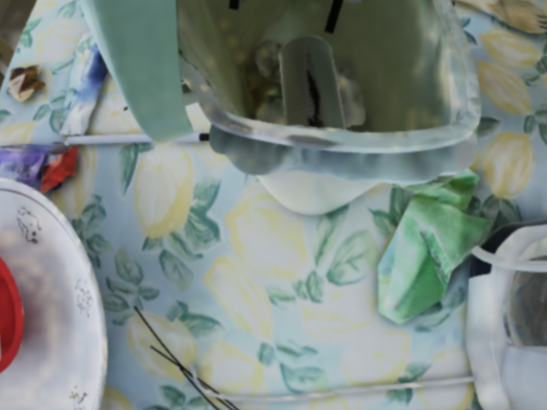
1. Say the depth of the green cloth located at (x=422, y=264).
(1) 0.415 m (2) 0.292 m
(1) 0.415 m
2. Could you estimate how far the surface at (x=348, y=10) is from the camera?
(1) 0.152 m (2) 0.399 m (3) 0.246 m (4) 0.647 m
(2) 0.399 m
3. how far apart the surface at (x=534, y=212) and the green cloth located at (x=422, y=264)
(1) 0.092 m (2) 0.167 m
(2) 0.167 m
